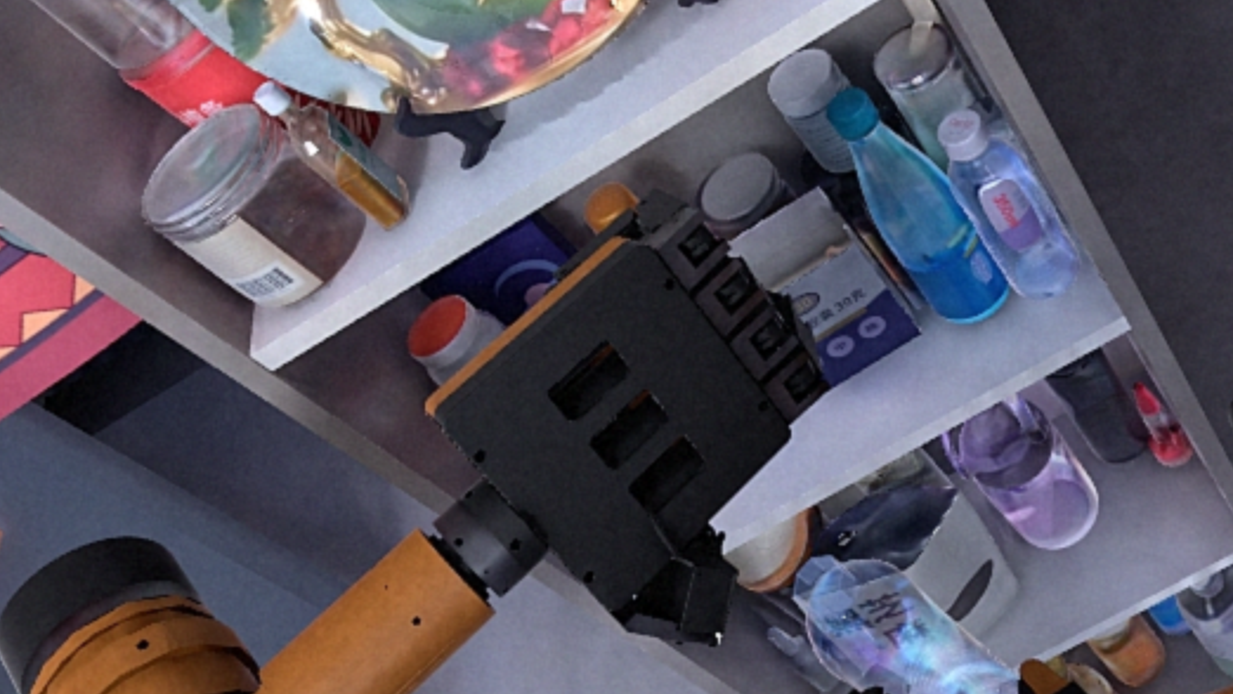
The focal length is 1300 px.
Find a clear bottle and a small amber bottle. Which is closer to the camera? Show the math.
Clear bottle: pixel (1047, 246), depth: about 92.3 cm
Small amber bottle: pixel (374, 175), depth: about 73.5 cm
Comparison: 73.5 < 92.3
Closer: small amber bottle
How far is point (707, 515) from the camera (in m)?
0.61
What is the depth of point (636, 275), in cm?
57.8
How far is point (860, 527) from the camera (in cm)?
123.6
